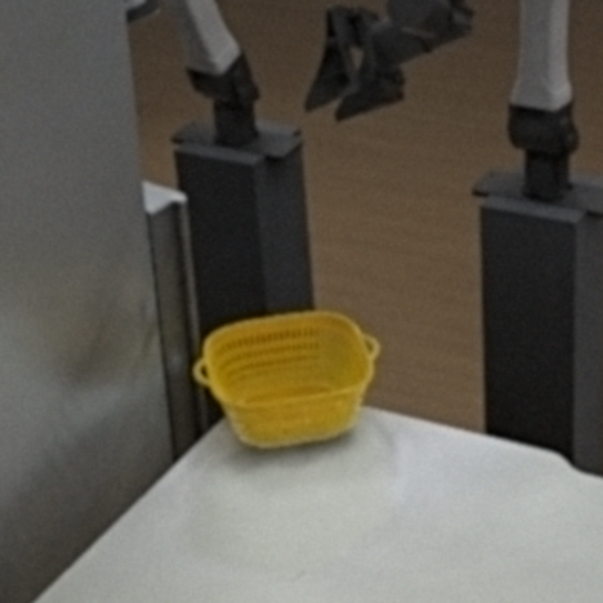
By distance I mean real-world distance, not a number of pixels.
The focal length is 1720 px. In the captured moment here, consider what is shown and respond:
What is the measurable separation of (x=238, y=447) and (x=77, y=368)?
237 mm

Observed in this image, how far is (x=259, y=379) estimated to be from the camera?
2.184 meters

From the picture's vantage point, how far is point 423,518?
193.0cm

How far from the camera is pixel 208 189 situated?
8.446 ft

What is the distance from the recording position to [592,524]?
1.898 metres

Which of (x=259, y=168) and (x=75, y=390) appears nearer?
(x=75, y=390)

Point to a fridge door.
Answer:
(168, 208)

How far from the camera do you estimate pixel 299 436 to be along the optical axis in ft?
6.743

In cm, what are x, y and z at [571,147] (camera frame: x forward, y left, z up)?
(228.5, -35.8, 20.4)

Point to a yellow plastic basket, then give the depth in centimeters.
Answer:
(257, 408), 200.7 centimeters

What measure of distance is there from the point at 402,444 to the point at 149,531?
0.327m

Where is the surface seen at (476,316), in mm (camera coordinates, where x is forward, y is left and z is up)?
(3825, -389, -34)

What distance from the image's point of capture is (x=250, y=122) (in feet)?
8.397

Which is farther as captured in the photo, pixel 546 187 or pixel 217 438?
pixel 546 187

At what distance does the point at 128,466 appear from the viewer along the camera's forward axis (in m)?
2.108

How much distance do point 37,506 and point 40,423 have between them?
0.336 feet

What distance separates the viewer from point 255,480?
2.017m

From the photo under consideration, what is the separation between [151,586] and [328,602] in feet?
0.644
